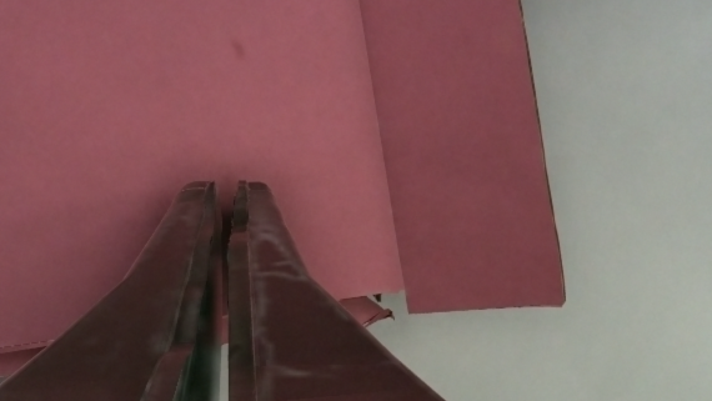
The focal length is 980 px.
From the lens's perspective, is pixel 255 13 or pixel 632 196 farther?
pixel 632 196

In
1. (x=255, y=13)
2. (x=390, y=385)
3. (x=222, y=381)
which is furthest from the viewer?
(x=222, y=381)

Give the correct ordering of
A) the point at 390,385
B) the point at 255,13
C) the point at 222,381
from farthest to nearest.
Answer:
the point at 222,381
the point at 255,13
the point at 390,385

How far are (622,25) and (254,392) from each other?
0.135m

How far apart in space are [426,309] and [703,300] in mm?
70

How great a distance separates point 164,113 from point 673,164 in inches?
3.87

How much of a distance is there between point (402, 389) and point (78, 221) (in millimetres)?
86

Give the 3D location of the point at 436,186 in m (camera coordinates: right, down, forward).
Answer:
(0.012, -0.002, 0.145)

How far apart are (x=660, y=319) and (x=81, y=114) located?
11.3 centimetres

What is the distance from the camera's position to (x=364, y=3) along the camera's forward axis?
14.8 cm

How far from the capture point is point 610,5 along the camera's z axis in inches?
7.49

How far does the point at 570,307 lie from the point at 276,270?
9.8 cm

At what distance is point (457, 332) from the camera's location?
0.186 m

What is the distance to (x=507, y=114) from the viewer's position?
0.454ft

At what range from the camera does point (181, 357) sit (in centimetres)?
8.2

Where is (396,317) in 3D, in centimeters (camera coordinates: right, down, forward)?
(0.7, 2.2, 18.4)

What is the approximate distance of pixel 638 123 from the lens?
0.190 m

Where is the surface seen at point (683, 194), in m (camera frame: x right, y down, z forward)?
(0.061, -0.001, 0.191)

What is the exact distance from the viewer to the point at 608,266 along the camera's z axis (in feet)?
0.621

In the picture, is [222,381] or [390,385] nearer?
[390,385]

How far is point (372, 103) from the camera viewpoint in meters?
0.148

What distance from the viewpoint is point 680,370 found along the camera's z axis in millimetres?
191
